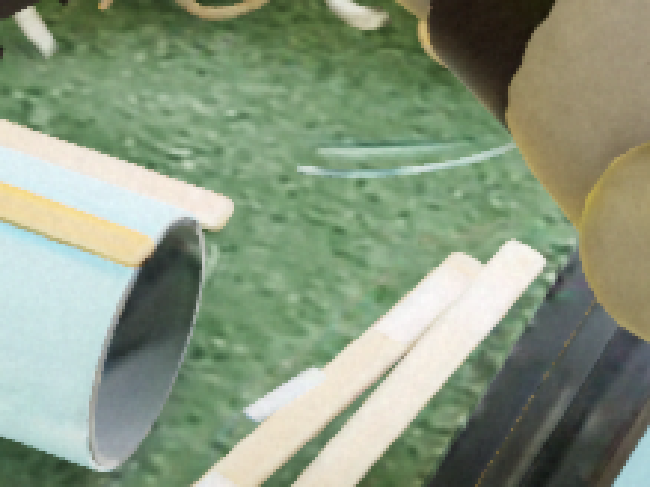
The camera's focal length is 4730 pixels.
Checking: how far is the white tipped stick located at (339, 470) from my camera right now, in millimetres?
1116 millimeters
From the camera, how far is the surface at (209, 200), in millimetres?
1182 millimeters
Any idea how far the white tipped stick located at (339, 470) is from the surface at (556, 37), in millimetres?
401 millimeters
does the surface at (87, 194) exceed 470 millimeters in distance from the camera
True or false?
true
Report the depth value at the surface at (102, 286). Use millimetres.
1074 millimeters
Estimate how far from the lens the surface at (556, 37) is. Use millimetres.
726 millimeters
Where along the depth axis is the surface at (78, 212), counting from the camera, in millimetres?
1084 millimeters
